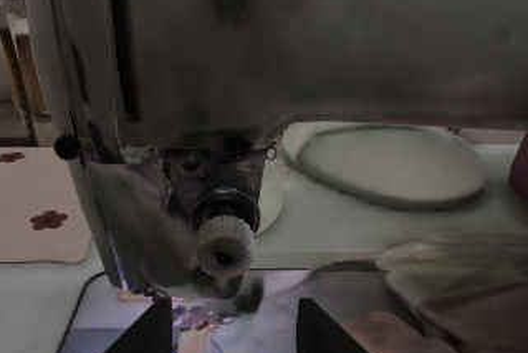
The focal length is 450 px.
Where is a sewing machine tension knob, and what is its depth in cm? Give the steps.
Location: (214, 247)
Endpoints: (225, 213), (225, 278)
Apparent size = 278 - 213 = 65 px
Real size ≈ 2.0 cm
Distance = focal length · real size / apparent size = 450 · 2.0 / 65 = 13.8 cm
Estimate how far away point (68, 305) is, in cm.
30.0
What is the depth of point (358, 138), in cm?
43.1
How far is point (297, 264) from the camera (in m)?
0.335
